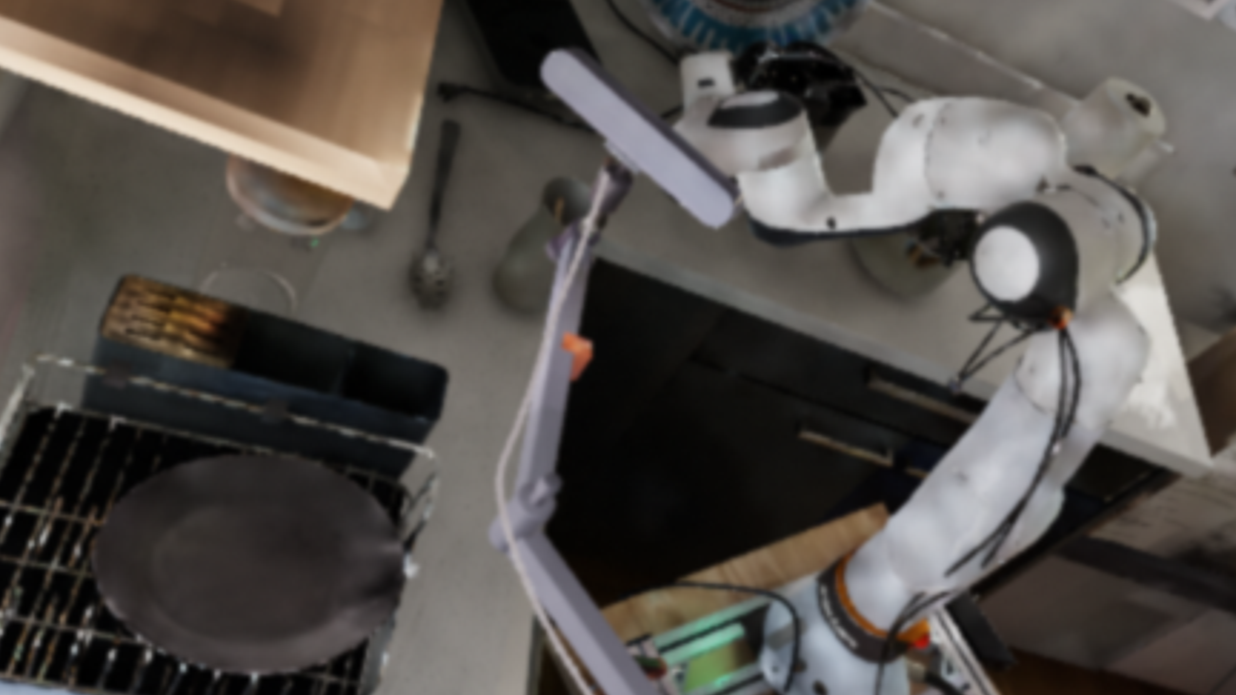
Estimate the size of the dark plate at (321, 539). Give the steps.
True size: about 24.5 cm
Edges: (92, 564), (406, 564)
Apparent size = 406 - 92 = 314 px
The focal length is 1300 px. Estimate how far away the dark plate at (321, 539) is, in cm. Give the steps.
Distance = focal length * true size / apparent size = 1300 * 24.5 / 314 = 101.4 cm
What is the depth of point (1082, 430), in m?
1.26
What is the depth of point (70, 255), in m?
1.30
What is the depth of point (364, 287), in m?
1.46
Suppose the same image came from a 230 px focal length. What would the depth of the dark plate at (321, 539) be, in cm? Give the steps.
Distance = focal length * true size / apparent size = 230 * 24.5 / 314 = 17.9 cm
